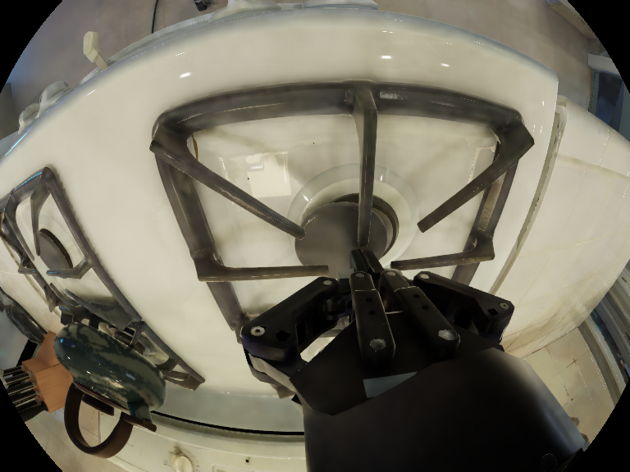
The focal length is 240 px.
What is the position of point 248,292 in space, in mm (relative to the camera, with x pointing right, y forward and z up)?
(-68, 230, -57)

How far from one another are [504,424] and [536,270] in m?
0.318

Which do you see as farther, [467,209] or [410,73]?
[467,209]

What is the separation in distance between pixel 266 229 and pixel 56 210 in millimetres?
275

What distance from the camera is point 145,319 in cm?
25.5

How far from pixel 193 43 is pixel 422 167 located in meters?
0.176

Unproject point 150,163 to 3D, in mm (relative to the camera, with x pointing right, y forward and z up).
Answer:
(-118, 137, 52)

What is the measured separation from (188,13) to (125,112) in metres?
1.068

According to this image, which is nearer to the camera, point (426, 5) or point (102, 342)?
point (102, 342)

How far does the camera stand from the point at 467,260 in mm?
160

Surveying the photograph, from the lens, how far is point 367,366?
0.223ft

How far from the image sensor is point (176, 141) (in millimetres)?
113

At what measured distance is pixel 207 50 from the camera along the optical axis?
96 millimetres

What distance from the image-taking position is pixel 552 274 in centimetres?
21.9

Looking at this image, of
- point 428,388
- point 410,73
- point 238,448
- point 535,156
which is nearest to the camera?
point 428,388

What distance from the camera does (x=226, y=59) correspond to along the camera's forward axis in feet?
0.337

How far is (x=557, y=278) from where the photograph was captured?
8.97 inches
